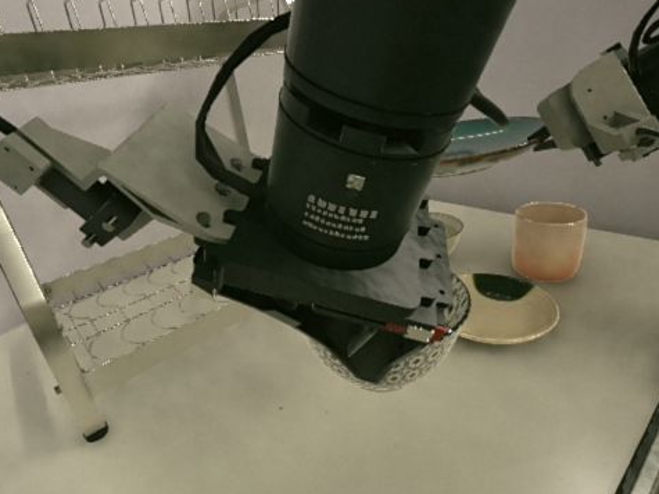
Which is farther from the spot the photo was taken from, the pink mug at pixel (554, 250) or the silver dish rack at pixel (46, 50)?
pink mug
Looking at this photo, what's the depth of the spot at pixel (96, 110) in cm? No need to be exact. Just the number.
66
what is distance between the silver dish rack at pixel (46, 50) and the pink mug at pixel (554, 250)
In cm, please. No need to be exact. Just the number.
60
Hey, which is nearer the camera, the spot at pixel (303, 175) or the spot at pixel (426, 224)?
spot at pixel (303, 175)
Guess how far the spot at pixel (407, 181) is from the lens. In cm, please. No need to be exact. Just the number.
12
